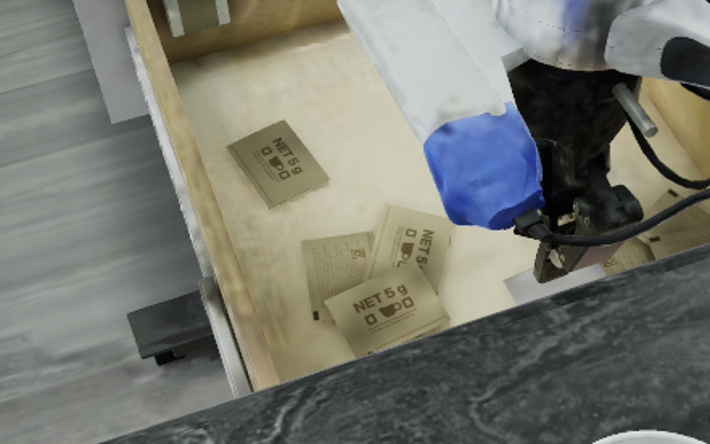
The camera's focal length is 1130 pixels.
Report the depth value at the brown packet at (422,243).
0.71 metres
What's the depth of the small packet at (345,269) in this frame?
0.70 metres
distance from the brown packet at (422,243) to the small packet at (345,269)?
0.05 metres
Depth to the spot at (37,55), please.
1.84 metres
closer one? the spot at (255,261) / the spot at (200,309)
The spot at (255,261)
